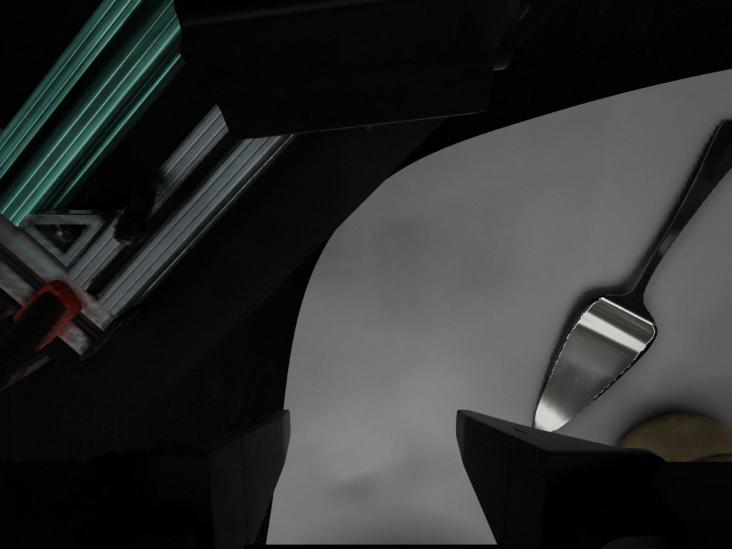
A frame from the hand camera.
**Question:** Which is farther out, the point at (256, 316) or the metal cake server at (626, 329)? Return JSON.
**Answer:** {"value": "point at (256, 316)"}

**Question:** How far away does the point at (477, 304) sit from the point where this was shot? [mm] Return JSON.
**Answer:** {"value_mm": 326}

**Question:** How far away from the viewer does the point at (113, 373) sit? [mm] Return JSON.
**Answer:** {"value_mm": 345}

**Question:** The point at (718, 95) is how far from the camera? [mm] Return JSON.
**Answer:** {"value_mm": 291}

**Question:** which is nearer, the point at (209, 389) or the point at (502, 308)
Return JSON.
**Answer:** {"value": "point at (502, 308)"}

